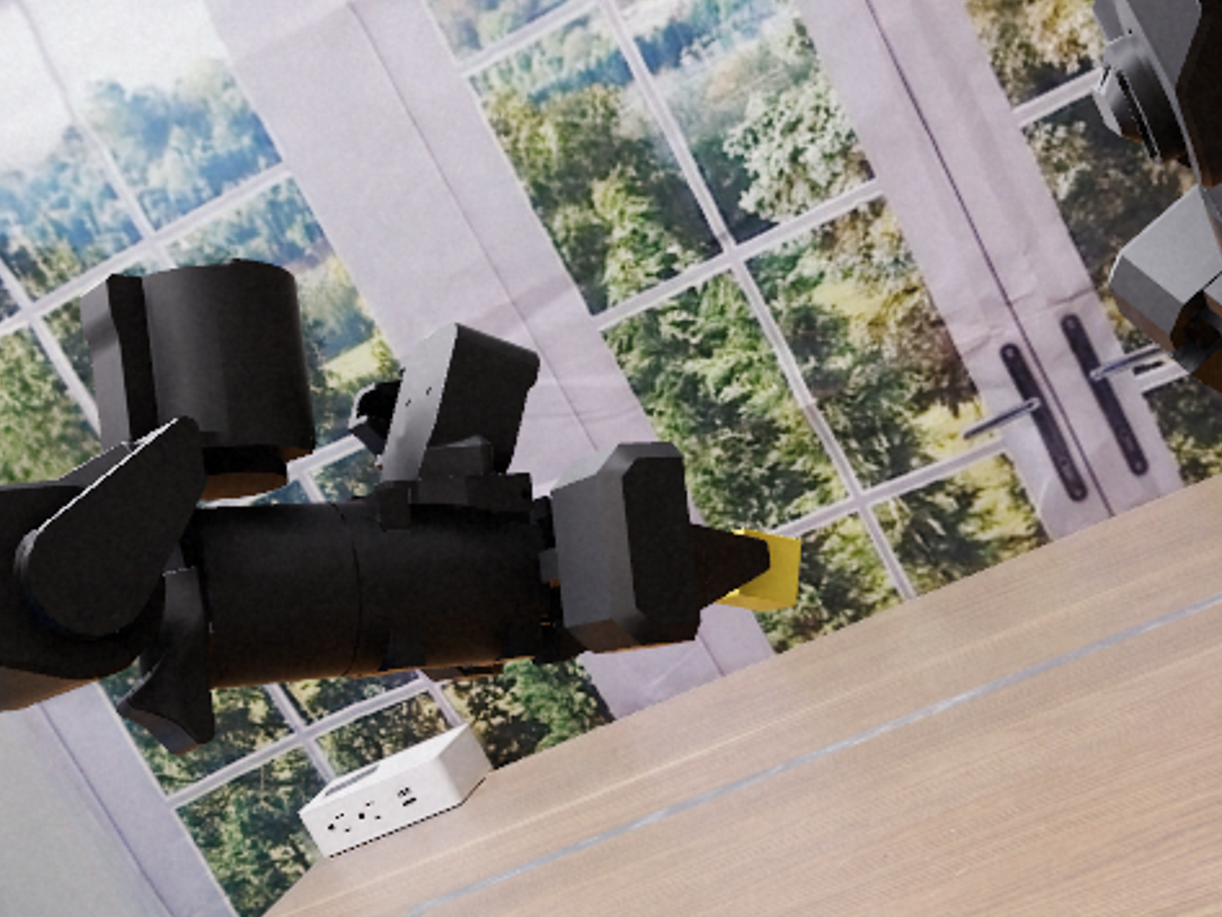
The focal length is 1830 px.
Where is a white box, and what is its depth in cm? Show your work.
Pixel: (435, 781)
Edge pixels: (307, 830), (485, 755)
Size in the image = √((485 - 307)² + (830 - 755)²) = 193 px
Actual size ≈ 15.5 cm
Depth = focal length · actual size / size in the image = 1830 · 15.5 / 193 = 147.0 cm
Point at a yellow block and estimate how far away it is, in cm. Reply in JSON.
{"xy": [758, 597], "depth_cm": 65.7}
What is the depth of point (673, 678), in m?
1.44
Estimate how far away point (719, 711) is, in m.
1.33
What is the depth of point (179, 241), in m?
1.38
